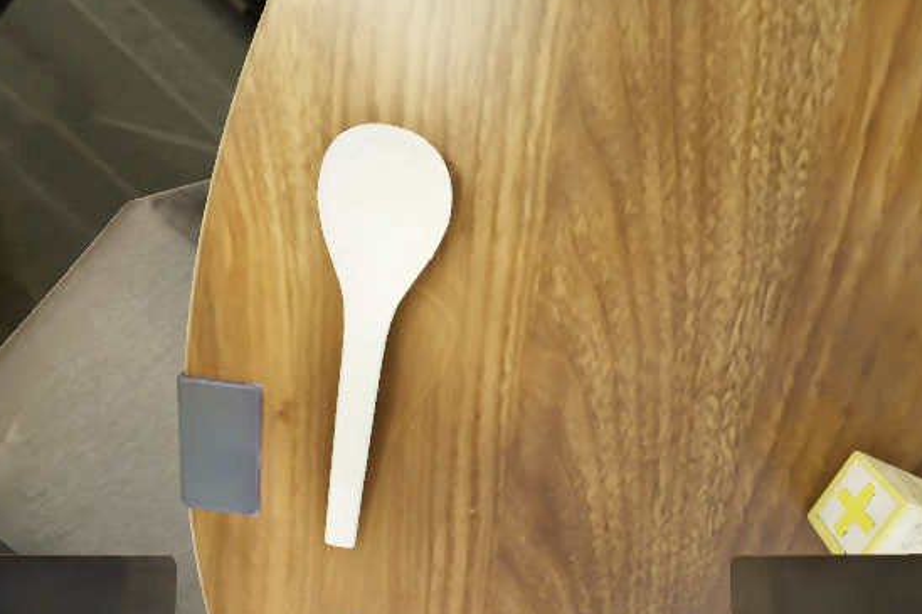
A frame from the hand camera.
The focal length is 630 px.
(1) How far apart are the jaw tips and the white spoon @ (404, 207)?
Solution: 0.109 m
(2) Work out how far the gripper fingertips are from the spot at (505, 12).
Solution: 0.138 m
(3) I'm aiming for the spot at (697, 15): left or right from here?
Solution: right
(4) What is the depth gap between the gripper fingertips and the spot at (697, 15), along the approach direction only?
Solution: 0.060 m
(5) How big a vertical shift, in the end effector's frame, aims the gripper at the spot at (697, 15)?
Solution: up 0.121 m
